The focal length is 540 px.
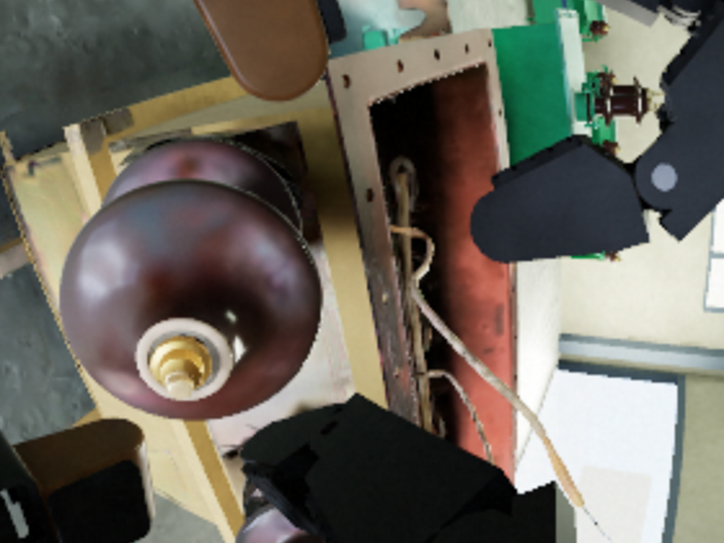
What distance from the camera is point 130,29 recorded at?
1.07m

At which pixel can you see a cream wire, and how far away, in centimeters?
(510,394), 26.9 centimeters

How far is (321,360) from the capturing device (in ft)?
1.83

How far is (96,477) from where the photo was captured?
92 mm

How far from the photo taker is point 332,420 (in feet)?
0.32

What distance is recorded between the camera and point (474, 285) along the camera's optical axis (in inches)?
31.54

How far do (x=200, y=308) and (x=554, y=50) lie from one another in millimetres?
1609

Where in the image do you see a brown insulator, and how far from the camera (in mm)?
[125, 283], 225 mm

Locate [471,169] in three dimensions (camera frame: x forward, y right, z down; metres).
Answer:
(0.718, 0.152, -0.138)

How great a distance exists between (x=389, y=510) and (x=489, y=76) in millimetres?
673

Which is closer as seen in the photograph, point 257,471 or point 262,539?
point 257,471

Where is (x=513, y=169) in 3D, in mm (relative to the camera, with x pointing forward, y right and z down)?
(88, 26, -17)

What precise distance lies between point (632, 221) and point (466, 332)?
0.79 meters

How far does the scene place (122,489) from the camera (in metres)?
0.10

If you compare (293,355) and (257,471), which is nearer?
(257,471)

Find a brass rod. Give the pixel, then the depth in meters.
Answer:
(179, 358), 0.206 meters

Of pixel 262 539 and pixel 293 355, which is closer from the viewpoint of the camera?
pixel 293 355

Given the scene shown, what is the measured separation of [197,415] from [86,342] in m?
0.07

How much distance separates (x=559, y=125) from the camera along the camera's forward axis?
1.60 metres

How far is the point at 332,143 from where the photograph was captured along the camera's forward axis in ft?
1.49
